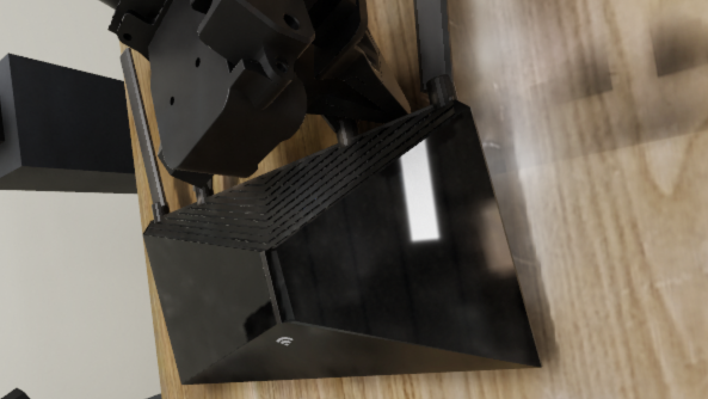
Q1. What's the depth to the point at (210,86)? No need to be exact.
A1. approx. 14 cm

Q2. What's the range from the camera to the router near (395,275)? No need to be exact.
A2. approx. 24 cm

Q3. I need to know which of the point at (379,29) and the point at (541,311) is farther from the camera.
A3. the point at (379,29)

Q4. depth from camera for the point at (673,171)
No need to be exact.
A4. approx. 21 cm

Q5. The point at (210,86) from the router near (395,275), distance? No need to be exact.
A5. approx. 14 cm

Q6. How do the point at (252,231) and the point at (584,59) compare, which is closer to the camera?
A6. the point at (584,59)

